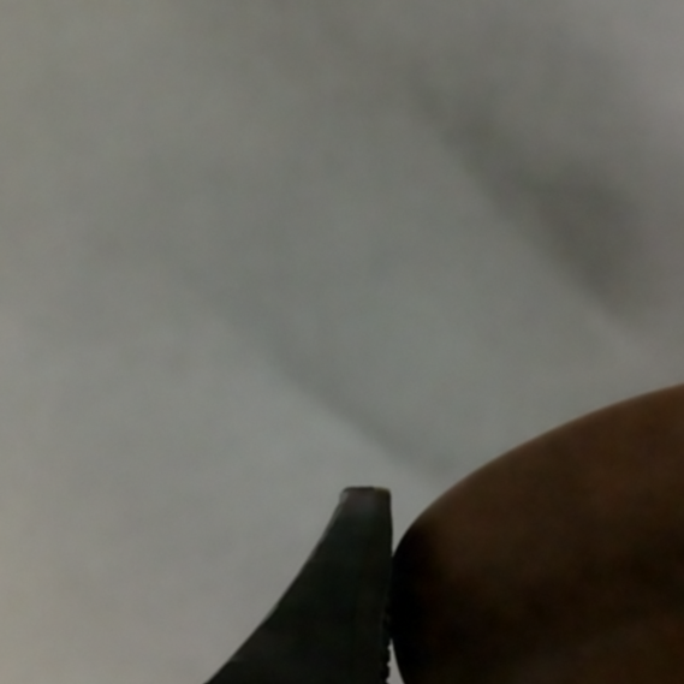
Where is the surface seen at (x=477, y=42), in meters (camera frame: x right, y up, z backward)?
(0.026, 0.056, -0.159)

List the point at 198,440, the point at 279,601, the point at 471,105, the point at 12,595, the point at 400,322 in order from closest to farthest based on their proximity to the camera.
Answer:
the point at 279,601 → the point at 471,105 → the point at 400,322 → the point at 198,440 → the point at 12,595

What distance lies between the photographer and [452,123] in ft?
0.549

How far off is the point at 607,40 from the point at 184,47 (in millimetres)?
80

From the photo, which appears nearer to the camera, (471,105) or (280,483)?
(471,105)

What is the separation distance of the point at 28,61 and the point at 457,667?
13.7 centimetres

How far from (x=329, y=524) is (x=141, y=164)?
100 millimetres

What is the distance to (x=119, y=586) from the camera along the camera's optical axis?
0.239 metres

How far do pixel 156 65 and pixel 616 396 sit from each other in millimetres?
122

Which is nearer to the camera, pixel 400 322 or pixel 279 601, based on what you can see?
pixel 279 601

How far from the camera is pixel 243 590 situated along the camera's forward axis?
0.775 feet

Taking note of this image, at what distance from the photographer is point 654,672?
9.4 centimetres

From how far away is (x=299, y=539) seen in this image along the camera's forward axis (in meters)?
0.225

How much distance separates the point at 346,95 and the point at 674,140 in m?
0.065

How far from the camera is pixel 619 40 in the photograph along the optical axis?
0.157 metres

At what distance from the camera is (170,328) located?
0.645 ft

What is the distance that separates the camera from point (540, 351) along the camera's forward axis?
0.192 metres

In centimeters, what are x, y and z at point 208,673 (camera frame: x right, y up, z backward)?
(-3.8, -9.5, -25.4)

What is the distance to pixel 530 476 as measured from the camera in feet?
0.330

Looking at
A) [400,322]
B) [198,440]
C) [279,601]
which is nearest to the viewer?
[279,601]

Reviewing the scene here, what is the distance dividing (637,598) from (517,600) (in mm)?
13

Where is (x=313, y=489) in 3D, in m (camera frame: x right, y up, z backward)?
(-0.007, -0.037, -0.217)

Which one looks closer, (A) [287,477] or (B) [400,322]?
(B) [400,322]
